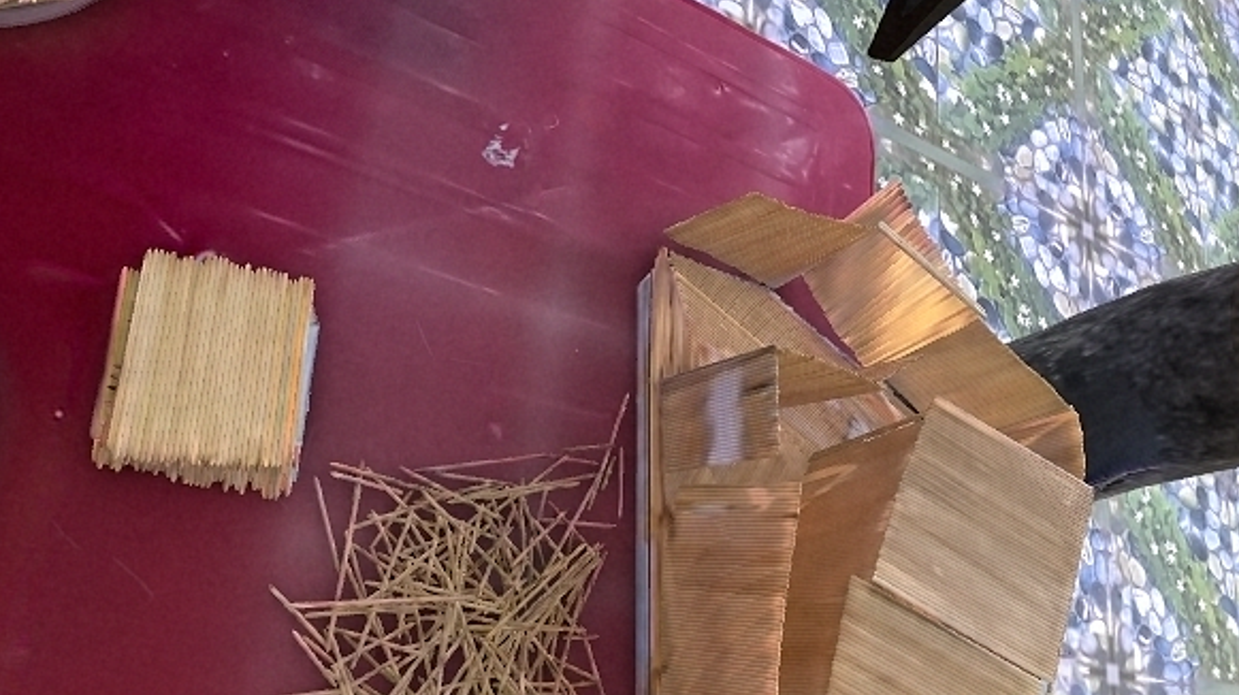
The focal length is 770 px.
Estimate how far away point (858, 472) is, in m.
0.327
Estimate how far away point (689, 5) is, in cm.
39.6
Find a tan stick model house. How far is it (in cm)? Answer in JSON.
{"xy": [787, 472], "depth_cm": 36.0}
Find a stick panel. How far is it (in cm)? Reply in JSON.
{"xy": [254, 354], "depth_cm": 26.3}
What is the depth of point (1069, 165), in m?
1.468
